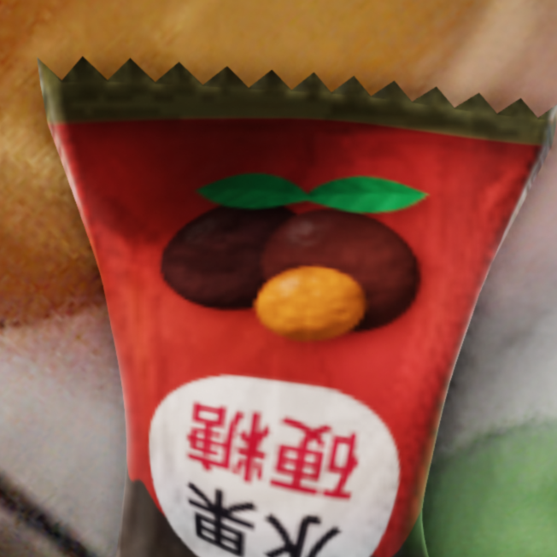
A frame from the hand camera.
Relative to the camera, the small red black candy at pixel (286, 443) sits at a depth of 8 centimeters.
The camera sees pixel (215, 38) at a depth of 9 centimeters.
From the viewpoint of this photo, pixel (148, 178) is 8 centimeters away.
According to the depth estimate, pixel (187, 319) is 8 centimeters from the camera.
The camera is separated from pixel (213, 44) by 9 centimeters.
